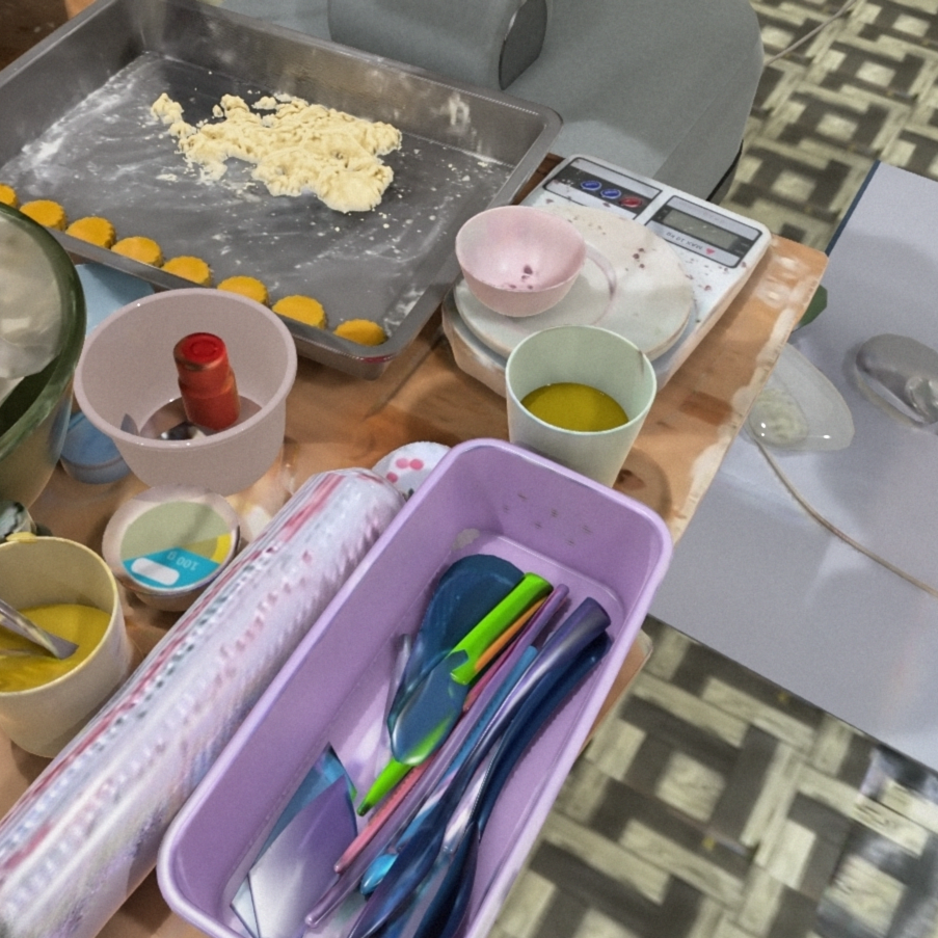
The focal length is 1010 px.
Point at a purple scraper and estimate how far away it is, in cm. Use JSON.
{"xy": [302, 856], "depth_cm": 50.3}
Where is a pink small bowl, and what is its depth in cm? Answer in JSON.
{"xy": [521, 259], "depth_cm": 69.4}
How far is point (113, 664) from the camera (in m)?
0.50
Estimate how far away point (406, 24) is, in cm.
100.2
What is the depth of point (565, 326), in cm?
59.8
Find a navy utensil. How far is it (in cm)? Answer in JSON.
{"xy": [456, 894], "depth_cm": 48.1}
